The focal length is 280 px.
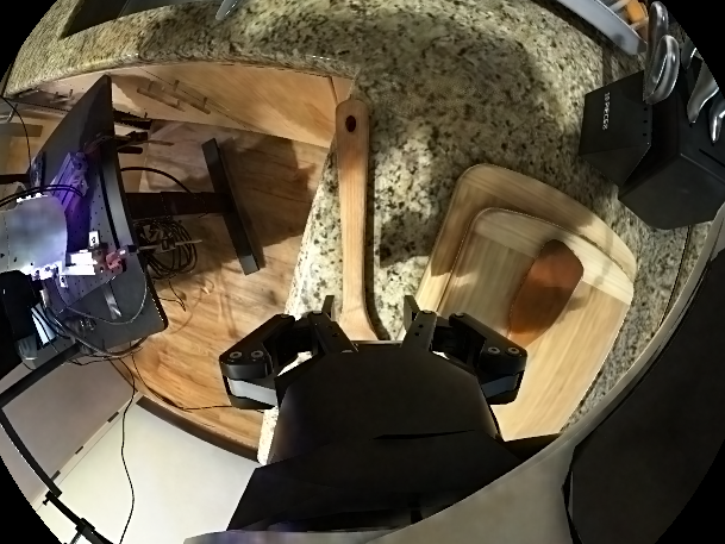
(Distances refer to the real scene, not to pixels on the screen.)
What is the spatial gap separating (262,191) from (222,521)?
1.639 metres

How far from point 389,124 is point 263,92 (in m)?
0.359

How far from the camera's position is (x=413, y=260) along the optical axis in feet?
0.918

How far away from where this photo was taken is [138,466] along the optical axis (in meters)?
0.907

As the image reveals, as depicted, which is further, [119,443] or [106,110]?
[119,443]

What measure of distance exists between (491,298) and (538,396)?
174 millimetres

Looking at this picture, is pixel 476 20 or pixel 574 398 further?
pixel 574 398

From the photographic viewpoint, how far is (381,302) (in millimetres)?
291

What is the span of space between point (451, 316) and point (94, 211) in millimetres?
645

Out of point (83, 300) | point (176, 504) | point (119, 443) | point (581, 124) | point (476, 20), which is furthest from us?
point (119, 443)

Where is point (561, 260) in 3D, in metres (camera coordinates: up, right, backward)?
(0.012, 0.205, -0.236)

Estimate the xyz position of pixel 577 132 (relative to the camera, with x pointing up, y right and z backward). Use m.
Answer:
(0.170, 0.266, -0.240)

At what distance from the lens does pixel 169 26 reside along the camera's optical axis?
0.204 m

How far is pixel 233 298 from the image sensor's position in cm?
119.5

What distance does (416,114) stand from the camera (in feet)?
0.803

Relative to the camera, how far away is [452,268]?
0.862 feet

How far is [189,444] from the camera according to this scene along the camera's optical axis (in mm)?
1237
